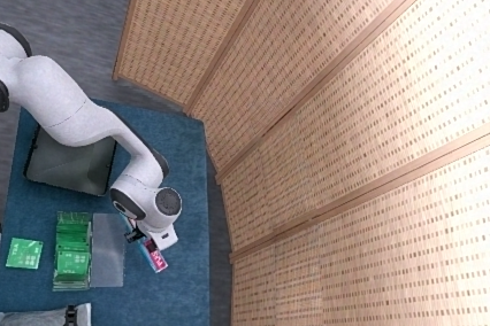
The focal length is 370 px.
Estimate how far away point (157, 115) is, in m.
1.522
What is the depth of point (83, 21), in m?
2.343
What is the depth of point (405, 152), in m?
1.127
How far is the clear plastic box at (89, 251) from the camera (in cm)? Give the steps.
Real span ≈ 24.6 cm
Edges: (88, 290), (91, 213)
Span in pixels = √((91 − 88)² + (290 − 213)²) = 77 px
Depth = focal length × real span ÷ span in pixels = 370 × 24.6 ÷ 77 = 118.2 cm
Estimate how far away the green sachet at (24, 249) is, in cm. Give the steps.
Real span ≈ 8.7 cm
Edges: (22, 267), (26, 240)
Span in pixels = √((26 − 22)² + (267 − 240)²) = 27 px
Depth = focal length × real span ÷ span in pixels = 370 × 8.7 ÷ 27 = 119.2 cm
